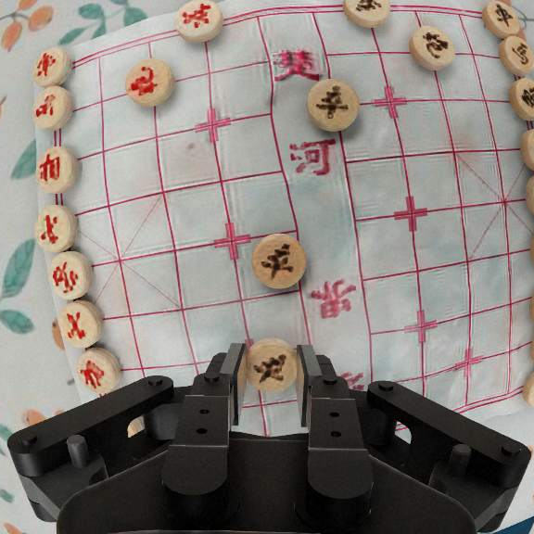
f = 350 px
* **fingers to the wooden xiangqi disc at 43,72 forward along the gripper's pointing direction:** 1.1 cm
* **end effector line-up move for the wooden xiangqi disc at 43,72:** 12.8 cm to the left, 15.3 cm up
